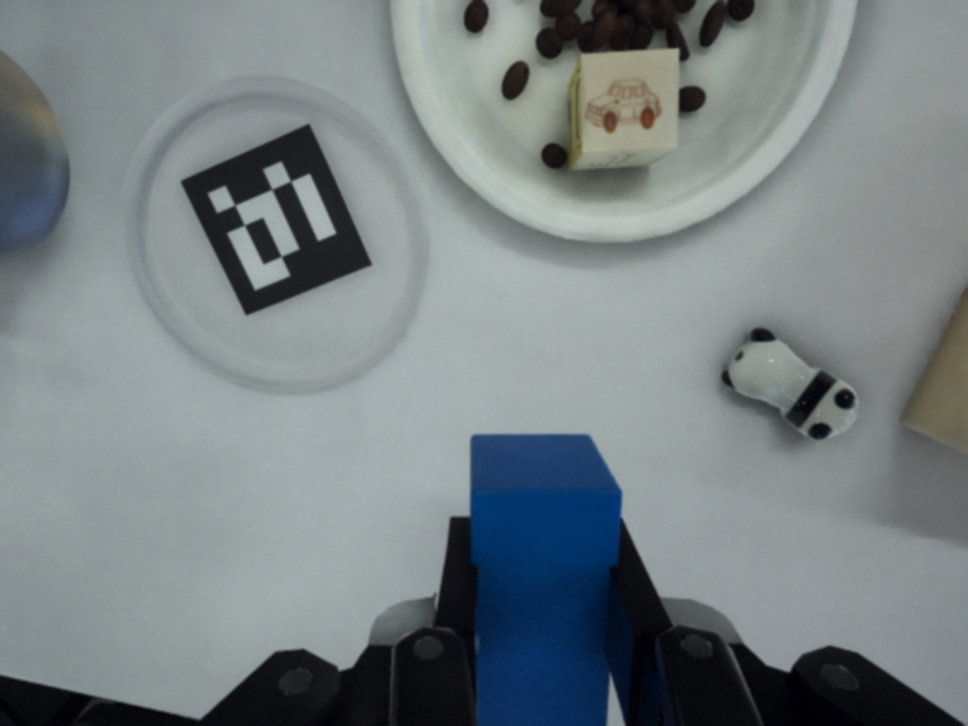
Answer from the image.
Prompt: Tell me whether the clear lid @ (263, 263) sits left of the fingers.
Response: yes

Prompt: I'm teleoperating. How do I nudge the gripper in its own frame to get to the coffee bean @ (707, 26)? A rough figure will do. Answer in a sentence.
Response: The hand-frame displacement from the fingertips to the coffee bean @ (707, 26) is 6 centimeters right, 14 centimeters up and 9 centimeters forward.

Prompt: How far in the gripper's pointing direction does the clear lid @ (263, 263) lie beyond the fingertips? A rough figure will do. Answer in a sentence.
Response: Measured along the approach axis, the fingertips are short of the clear lid @ (263, 263) by 10 centimeters.

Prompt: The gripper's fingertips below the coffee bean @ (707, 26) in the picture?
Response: Yes.

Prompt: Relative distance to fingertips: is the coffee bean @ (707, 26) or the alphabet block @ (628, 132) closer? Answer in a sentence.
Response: Of the alphabet block @ (628, 132) and the coffee bean @ (707, 26), the fingertips are closer to the alphabet block.

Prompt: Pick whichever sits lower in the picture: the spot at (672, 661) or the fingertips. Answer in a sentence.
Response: In the picture, the spot at (672, 661) appears lower than the fingertips.

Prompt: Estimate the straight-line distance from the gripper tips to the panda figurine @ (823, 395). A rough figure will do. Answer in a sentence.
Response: From the fingertips, the distance to the panda figurine @ (823, 395) comes to 14 centimeters.

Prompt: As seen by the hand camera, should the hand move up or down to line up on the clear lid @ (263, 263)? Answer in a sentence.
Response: In the camera picture, the jaws need to travel toward the clear lid @ (263, 263) by going up.

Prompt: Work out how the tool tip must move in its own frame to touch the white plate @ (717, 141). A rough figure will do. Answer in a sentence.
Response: Measured from the fingertips in the gripper's own frame, the white plate @ (717, 141) lies 7 centimeters right, 11 centimeters up and 10 centimeters forward.

